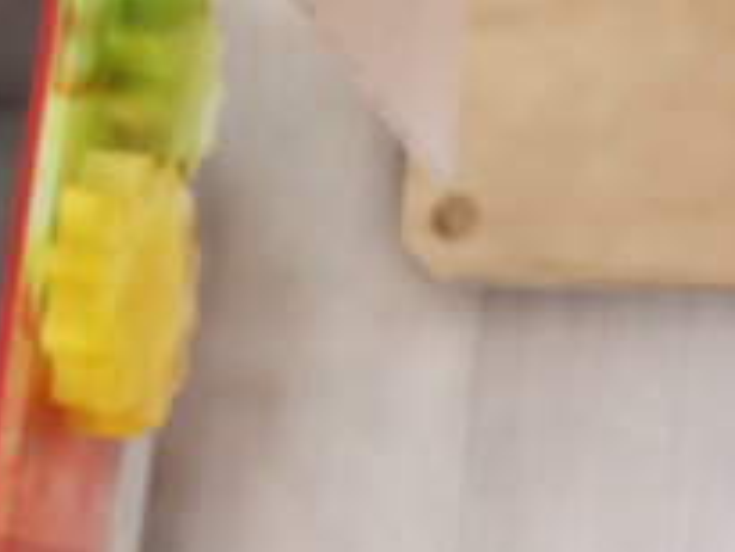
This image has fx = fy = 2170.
Judging by eye, the spot at pixel (496, 16) is 36.8 cm from the camera.
The scene depth at the spot at pixel (489, 59) is 36.7 cm.
Looking through the camera, the spot at pixel (62, 112) is about 27.9 cm away.
The camera sees the spot at pixel (23, 198) at a depth of 27.8 cm.
Looking through the camera, the spot at pixel (26, 256) is about 27.7 cm away.
In this image, the depth of the spot at pixel (625, 241) is roughly 35.6 cm.
The spot at pixel (726, 91) sits 35.7 cm from the camera.
The distance of the spot at pixel (489, 59) from the spot at pixel (625, 241) is about 3.9 cm.
